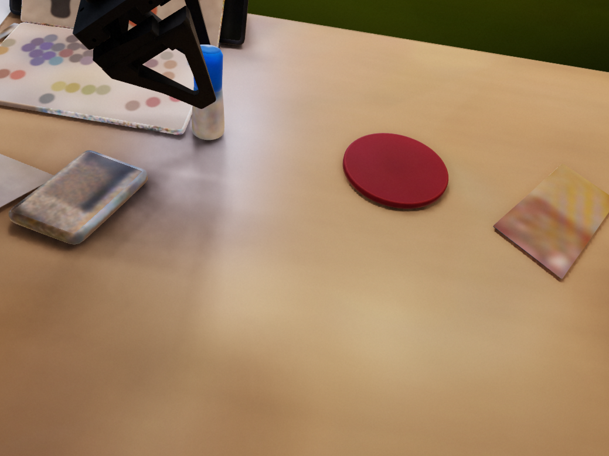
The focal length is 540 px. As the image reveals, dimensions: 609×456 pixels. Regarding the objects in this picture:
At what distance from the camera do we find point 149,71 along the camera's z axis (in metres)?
0.373

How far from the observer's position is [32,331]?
12.66 inches

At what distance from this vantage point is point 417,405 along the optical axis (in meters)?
0.323

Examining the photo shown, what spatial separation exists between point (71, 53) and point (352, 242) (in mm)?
332

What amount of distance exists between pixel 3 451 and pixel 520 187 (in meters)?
0.420

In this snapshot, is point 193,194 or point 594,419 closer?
point 594,419

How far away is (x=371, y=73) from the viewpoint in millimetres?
562

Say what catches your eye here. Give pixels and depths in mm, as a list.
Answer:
- yellow reddish rectangular card [565, 224]: 442 mm
- small rounded rectangular box [71, 218]: 371 mm
- long thin strip [7, 32]: 525 mm
- red round coaster [399, 181]: 446 mm

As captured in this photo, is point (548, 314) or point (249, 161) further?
point (249, 161)

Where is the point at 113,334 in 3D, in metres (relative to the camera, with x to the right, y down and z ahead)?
(-0.117, 0.065, 0.327)

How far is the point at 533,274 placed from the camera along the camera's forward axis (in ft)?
1.328

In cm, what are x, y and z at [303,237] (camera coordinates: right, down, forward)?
(-0.1, 0.7, 40.0)

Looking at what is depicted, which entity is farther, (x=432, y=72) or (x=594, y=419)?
(x=432, y=72)

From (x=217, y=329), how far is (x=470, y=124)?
32.5 cm

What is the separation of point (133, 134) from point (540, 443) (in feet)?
1.218

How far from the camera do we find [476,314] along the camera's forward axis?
37.4 cm

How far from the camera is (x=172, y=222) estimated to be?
39.3 centimetres

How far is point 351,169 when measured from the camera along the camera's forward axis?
44.9 centimetres
